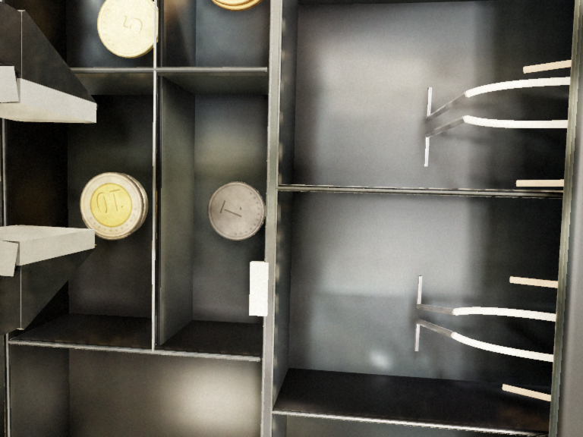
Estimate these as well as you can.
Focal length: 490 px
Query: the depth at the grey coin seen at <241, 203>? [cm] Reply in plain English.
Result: 19.9 cm from the camera.
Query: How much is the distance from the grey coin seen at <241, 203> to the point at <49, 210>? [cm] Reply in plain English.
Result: Somewhere around 7.7 cm.
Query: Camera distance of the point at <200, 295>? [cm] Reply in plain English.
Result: It's roughly 20.7 cm from the lens.
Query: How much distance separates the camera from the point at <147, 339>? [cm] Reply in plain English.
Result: The camera is 18.1 cm from the point at <147, 339>.
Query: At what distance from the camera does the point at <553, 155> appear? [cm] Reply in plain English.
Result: Approximately 18.6 cm.
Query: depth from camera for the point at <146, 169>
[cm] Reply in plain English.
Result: I'd say 20.6 cm.
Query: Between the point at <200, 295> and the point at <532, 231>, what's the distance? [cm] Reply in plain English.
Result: My estimate is 13.5 cm.
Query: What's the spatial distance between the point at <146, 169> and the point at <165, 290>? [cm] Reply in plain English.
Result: Best guess: 5.7 cm.
